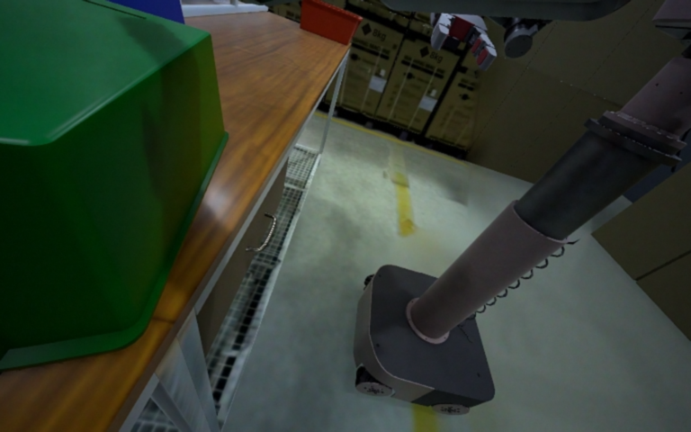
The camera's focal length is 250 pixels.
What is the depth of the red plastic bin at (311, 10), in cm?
131.9
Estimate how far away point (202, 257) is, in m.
0.239
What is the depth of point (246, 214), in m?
0.309
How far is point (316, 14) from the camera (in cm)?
134.2
